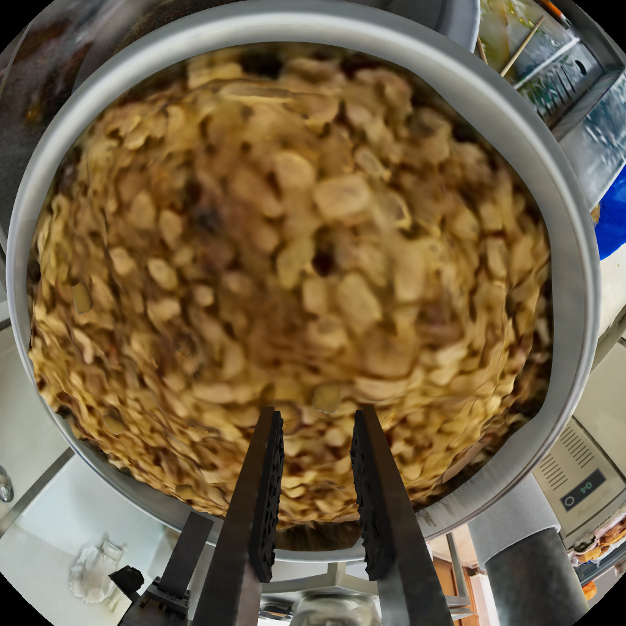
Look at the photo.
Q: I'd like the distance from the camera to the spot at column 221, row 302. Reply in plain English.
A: Estimated at 9.6 centimeters.
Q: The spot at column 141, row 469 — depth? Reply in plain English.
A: Estimated at 15.4 centimeters.
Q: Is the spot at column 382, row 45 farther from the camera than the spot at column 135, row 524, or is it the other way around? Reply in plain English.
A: I think the spot at column 135, row 524.
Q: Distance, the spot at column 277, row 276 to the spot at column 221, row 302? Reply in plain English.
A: Approximately 2.4 centimeters.
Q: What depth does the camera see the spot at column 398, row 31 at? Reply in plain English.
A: The depth is 5.7 centimeters.
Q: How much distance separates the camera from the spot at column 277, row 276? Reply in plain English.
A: Roughly 8.7 centimeters.
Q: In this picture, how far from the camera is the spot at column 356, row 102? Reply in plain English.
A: I'd say 7.6 centimeters.
